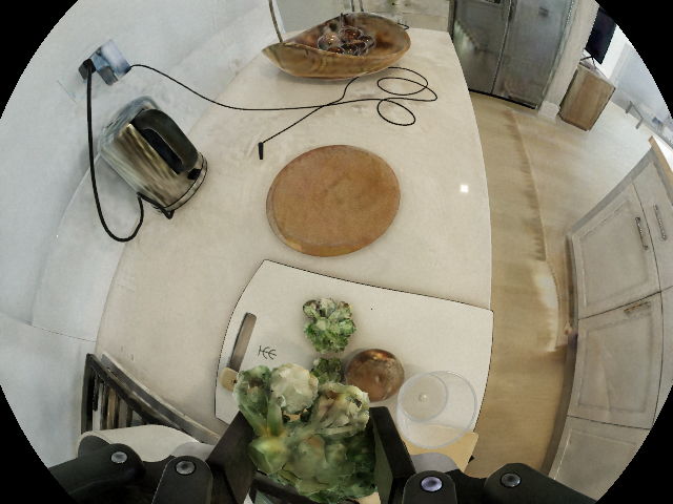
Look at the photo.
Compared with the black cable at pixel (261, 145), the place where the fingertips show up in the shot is lower.
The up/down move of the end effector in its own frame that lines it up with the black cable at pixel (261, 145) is 26.9cm up.
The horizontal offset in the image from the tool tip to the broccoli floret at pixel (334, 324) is 0.6cm to the right.
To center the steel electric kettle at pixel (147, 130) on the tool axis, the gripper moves 26.5cm to the left and 25.1cm up.
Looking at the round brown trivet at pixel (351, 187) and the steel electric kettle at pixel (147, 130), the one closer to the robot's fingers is the round brown trivet.
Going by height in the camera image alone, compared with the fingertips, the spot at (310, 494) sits lower.
